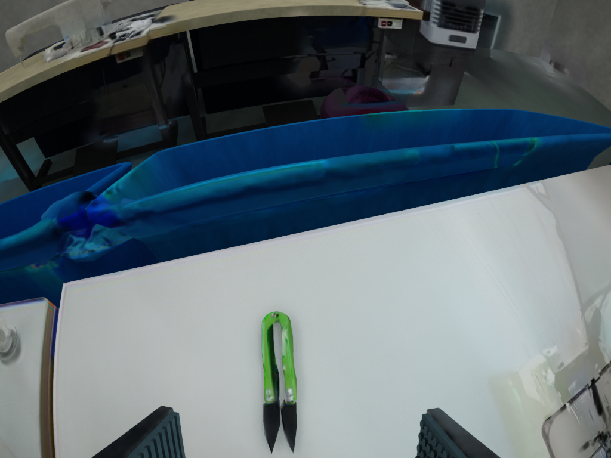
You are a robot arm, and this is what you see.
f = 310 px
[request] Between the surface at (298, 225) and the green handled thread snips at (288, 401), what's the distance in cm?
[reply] about 26.4cm
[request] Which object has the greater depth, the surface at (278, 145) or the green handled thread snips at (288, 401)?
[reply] the surface at (278, 145)
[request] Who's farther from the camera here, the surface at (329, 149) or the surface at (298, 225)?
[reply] the surface at (329, 149)
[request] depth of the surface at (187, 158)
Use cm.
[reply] about 65.6cm
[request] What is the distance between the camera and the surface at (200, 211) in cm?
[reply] about 32.8cm
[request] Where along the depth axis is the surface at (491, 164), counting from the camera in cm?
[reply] about 40.8cm
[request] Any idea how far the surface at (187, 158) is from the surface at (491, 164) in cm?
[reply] about 60.0cm
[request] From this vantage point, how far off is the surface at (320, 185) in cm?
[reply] about 34.5cm
